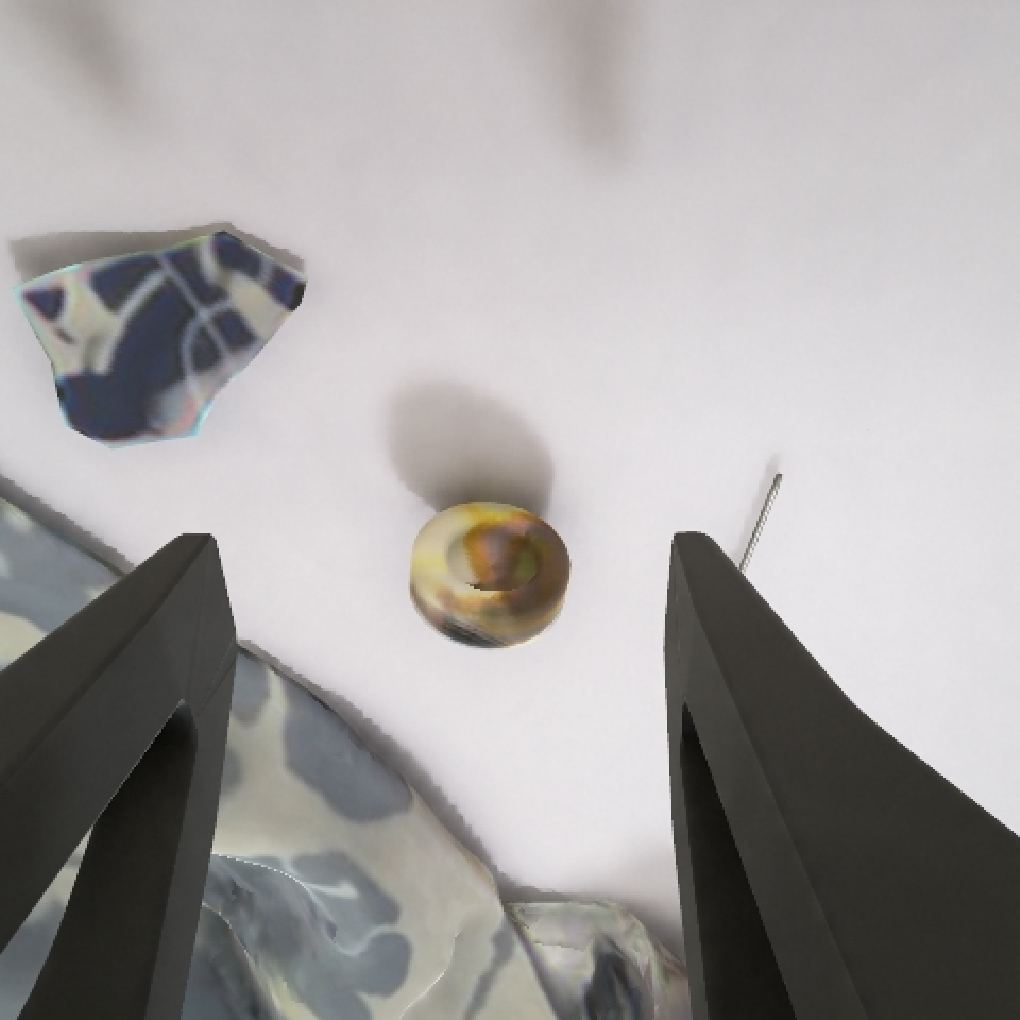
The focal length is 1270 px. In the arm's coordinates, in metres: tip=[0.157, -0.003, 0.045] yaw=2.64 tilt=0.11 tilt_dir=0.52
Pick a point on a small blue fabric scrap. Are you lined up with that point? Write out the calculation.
Small blue fabric scrap: at (94, 324)
Spot straight below the gripper: (480, 366)
Gap right in the picture ~ -0.040 m
Gap up in the picture ~ 0.006 m
Picture right, in the arm's axes = (cos(yaw), sin(yaw)) = (cos(2.64), sin(2.64)) = (-0.877, 0.481)
Picture up, in the arm's axes = (-sin(yaw), cos(yaw)) = (-0.481, -0.877)
Move = gap right * picture right + gap up * picture up = -0.040 * (-0.877, 0.481) + 0.006 * (-0.481, -0.877) = (0.032, -0.025) m
Goal = tip + move = (0.157, -0.003) + (0.032, -0.025) = (0.189, -0.028) m
Distance to move = sqrt(0.032**2 + (-0.025)**2) = 0.041 m
Lined up (within 0.02 m)? 0.041 >= 0.02, so no
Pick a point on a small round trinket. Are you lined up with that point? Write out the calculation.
Small round trinket: at (470, 581)
Spot straight below the gripper: (480, 366)
Gap right in the picture ~ -0.001 m
Gap up in the picture ~ -0.021 m
Picture right, in the arm's axes = (cos(yaw), sin(yaw)) = (cos(2.64), sin(2.64)) = (-0.877, 0.481)
Picture up, in the arm's axes = (-sin(yaw), cos(yaw)) = (-0.481, -0.877)
Move = gap right * picture right + gap up * picture up = -0.001 * (-0.877, 0.481) + (-0.021) * (-0.481, -0.877) = (0.011, 0.018) m
Goal = tip + move = (0.157, -0.003) + (0.011, 0.018) = (0.168, 0.015) m
Distance to move = sqrt(0.011**2 + 0.018**2) = 0.021 m
Lined up (within 0.02 m)? 0.021 >= 0.02, so no
